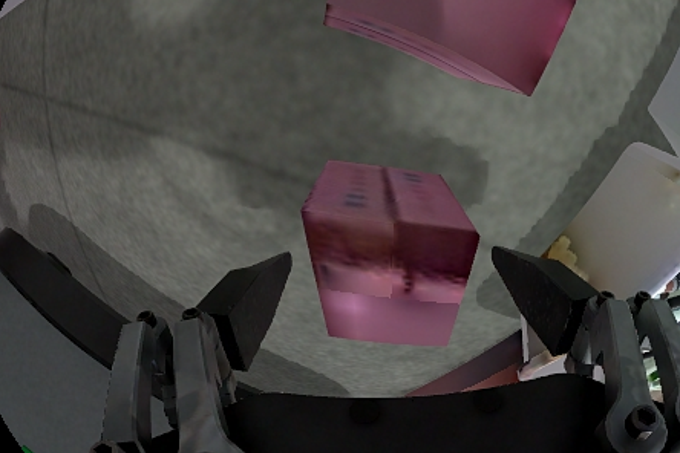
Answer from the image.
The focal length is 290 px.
The straight-line distance between the gripper tips and the surface at 248,391 is 21.4 cm.
The straight-line distance between the gripper tips and the surface at 588,233 is 12.2 cm.
The straight-line distance between the gripper tips and the surface at 516,349 is 19.2 cm.
